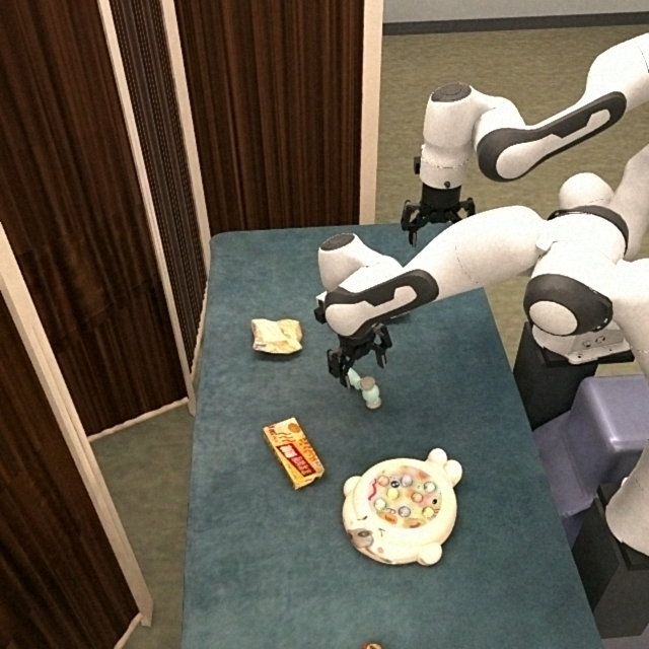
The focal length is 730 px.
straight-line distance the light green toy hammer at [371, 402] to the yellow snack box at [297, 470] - 24 centimeters
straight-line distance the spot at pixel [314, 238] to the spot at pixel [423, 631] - 112 centimeters
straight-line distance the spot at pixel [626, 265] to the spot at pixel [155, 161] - 141 centimeters
